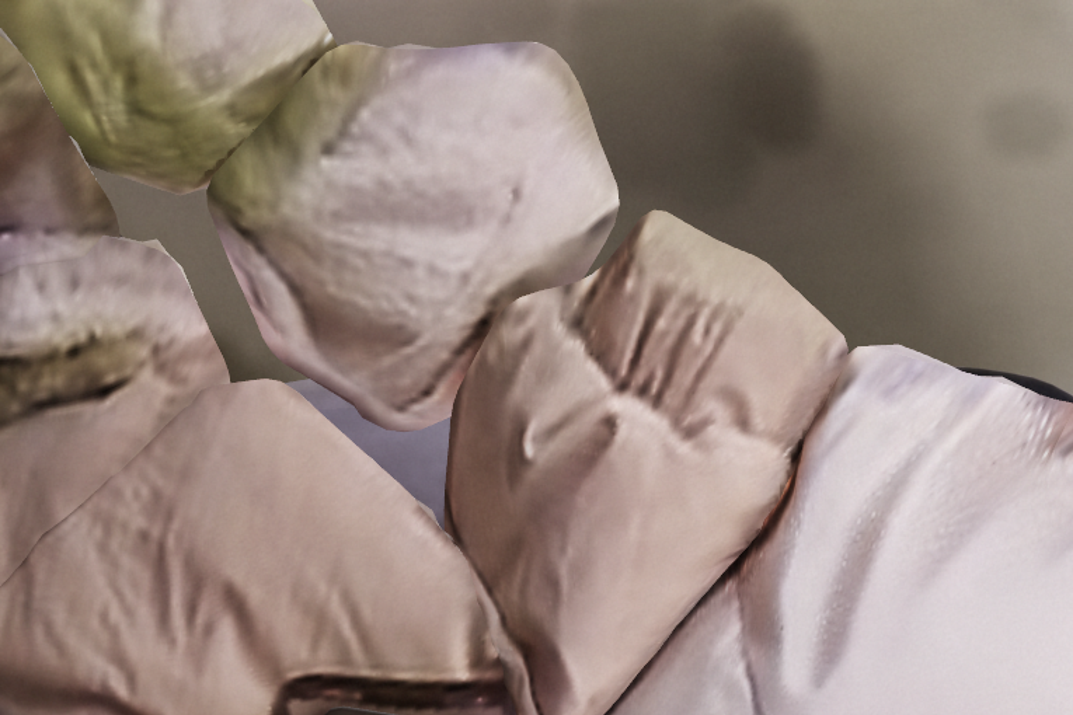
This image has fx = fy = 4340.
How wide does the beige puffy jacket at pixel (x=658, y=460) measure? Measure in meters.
0.13 m, roughly.
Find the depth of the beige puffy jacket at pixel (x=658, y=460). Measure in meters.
I'd say 1.28 m.
